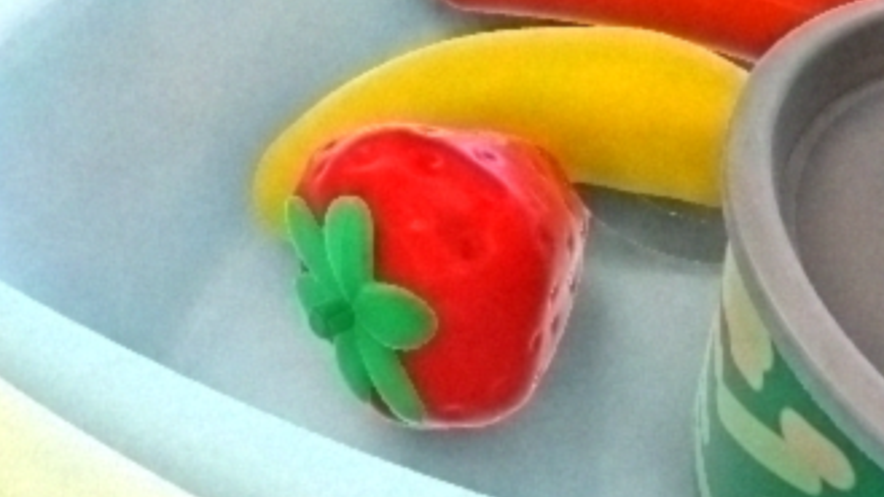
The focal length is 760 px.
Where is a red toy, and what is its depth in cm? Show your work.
Location: (396, 243)
Edge pixels: (414, 426), (445, 129)
Size in the image = sqrt((445 - 414)^2 + (426 - 129)^2) = 299 px
Physical size: about 3.4 cm
Distance = focal length * physical size / size in the image = 760 * 3.4 / 299 = 8.6 cm
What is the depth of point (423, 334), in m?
0.077
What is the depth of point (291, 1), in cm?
13.8
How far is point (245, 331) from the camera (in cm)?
11.9
